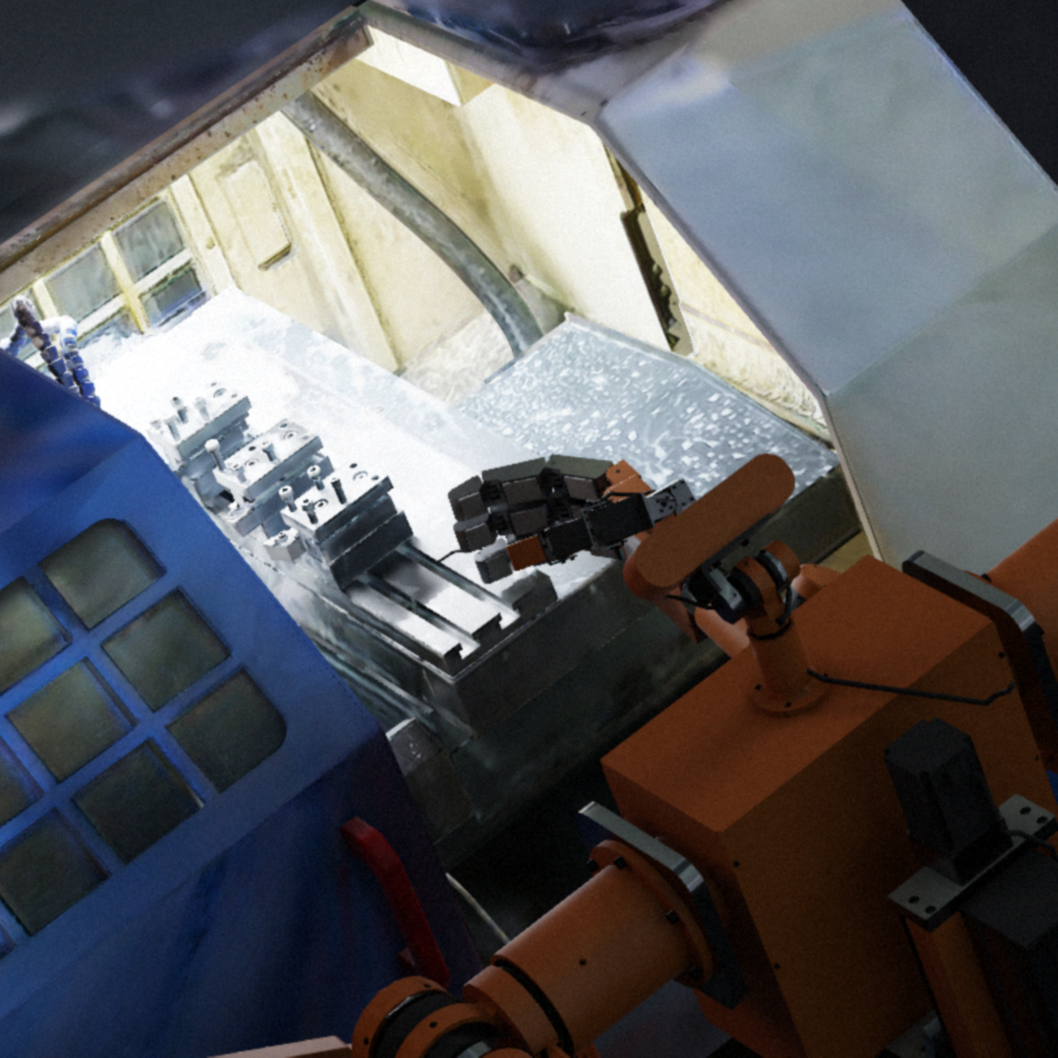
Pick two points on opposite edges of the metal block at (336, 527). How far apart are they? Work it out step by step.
Actual span ≈ 9.6 cm
Opposite edges: (308, 490), (368, 569)
Span in pixels = √((368 − 308)² + (569 − 490)²) = 99 px
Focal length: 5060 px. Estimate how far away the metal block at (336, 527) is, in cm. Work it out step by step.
Distance = focal length × actual span ÷ span in pixels = 5060 × 9.6 ÷ 99 = 490.7 cm
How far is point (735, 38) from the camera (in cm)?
468.0
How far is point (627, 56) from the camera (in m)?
4.699
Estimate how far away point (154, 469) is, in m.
4.444
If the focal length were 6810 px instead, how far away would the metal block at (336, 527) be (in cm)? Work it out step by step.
Distance = focal length × actual span ÷ span in pixels = 6810 × 9.6 ÷ 99 = 660.4 cm
